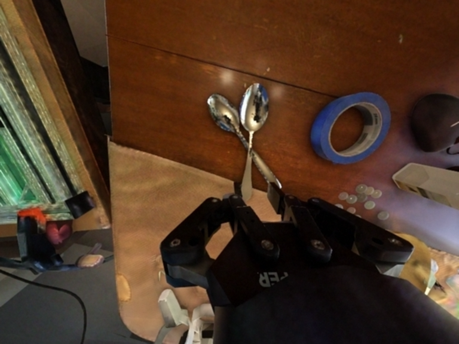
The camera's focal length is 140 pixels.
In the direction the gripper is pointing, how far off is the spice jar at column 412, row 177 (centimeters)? Still 7 cm.
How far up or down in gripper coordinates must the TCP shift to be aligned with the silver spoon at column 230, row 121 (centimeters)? For the arm to point straight at the silver spoon at column 230, row 121, its up/down shift in gripper coordinates is 8 cm up.
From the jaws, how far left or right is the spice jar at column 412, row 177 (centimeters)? Should be 30 cm to the right.
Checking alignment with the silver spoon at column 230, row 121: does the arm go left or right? It's left for the silver spoon at column 230, row 121.
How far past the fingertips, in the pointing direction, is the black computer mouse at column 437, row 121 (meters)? Approximately 0.07 m.
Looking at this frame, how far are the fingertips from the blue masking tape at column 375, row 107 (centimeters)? The fingertips are 22 cm from the blue masking tape at column 375, row 107.
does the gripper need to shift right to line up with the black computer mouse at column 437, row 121 yes
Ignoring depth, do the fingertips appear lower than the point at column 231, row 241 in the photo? No.
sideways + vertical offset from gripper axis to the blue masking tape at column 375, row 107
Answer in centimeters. To line the gripper up with the blue masking tape at column 375, row 107 in its own frame, it should move 19 cm to the right and 10 cm up.
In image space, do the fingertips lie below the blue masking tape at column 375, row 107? Yes.
